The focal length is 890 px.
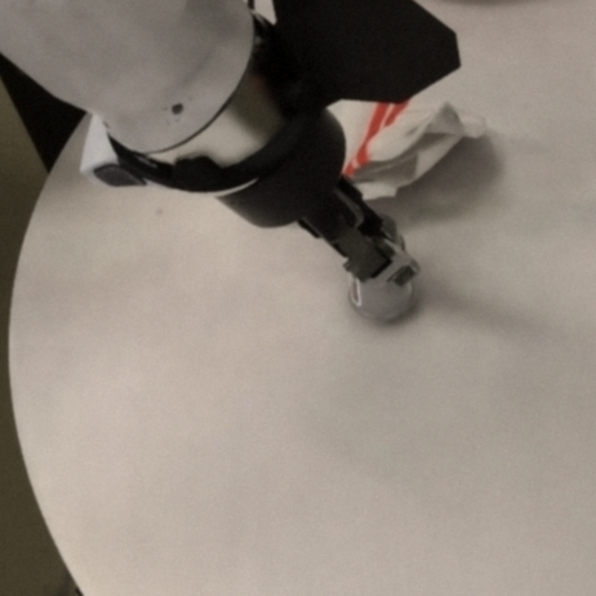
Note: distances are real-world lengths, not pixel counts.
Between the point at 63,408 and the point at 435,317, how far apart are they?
261 millimetres

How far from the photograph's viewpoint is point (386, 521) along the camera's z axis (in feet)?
1.72

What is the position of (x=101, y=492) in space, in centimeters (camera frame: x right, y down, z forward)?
(-12.6, 12.4, 56.2)

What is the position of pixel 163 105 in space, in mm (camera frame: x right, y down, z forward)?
(-58, -83, 381)

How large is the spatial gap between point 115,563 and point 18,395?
0.15m

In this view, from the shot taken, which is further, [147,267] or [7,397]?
[7,397]

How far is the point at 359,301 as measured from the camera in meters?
0.60

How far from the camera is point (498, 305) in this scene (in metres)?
0.61

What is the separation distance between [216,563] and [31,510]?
961 mm

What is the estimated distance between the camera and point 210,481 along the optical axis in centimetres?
55.6

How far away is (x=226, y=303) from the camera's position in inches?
25.35

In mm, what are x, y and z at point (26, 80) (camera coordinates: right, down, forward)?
(-256, -205, 828)

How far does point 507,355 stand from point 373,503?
0.13 m

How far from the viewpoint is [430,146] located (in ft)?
2.15

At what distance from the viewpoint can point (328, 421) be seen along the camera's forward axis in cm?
57.2

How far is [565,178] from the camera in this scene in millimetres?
671

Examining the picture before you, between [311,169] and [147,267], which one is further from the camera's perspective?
[147,267]

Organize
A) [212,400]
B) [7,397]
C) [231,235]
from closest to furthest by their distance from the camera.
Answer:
[212,400] < [231,235] < [7,397]

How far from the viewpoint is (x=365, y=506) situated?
53.3 cm

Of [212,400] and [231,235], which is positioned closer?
[212,400]

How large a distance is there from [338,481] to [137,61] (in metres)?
0.29

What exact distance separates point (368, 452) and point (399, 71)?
0.25 metres

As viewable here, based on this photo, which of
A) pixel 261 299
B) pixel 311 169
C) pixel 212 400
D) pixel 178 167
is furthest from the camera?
pixel 261 299
